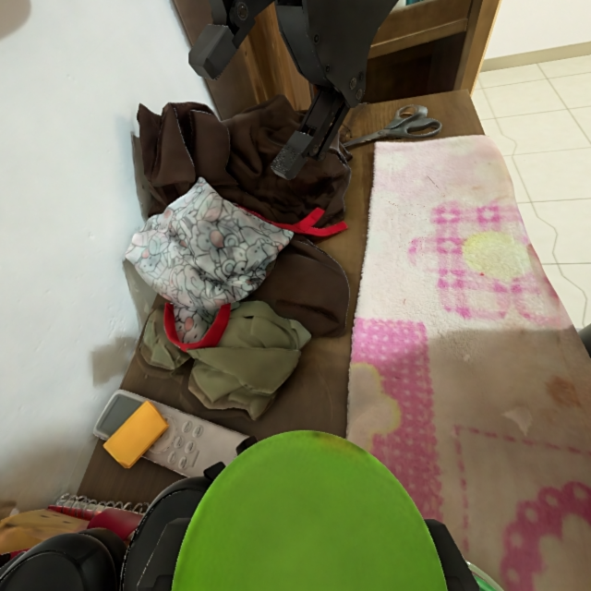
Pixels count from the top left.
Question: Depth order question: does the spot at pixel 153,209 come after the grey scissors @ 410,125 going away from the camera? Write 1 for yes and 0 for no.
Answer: 0

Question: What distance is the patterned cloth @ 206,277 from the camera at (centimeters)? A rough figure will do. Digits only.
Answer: 29

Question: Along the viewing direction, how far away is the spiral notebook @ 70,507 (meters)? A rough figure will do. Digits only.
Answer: 0.24

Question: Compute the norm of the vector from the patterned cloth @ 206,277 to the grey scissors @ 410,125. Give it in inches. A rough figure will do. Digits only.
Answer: 16

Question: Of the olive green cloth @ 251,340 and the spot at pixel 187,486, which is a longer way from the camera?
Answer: olive green cloth @ 251,340

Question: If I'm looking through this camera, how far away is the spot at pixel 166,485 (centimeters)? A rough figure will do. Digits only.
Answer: 25

